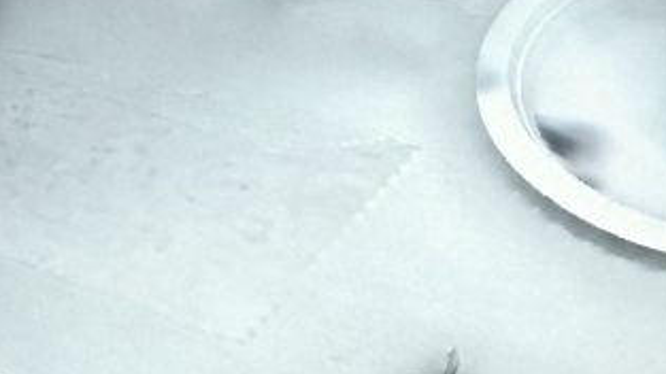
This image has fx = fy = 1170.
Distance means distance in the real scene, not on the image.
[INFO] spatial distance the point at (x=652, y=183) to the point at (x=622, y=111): 1.5 inches
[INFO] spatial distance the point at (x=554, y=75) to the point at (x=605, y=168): 2.1 inches
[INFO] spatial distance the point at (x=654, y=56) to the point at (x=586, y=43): 1.0 inches
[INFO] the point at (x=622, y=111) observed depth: 17.7 inches
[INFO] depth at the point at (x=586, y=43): 18.9 inches
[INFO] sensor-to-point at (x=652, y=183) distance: 16.6 inches
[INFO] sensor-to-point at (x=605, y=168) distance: 16.9 inches
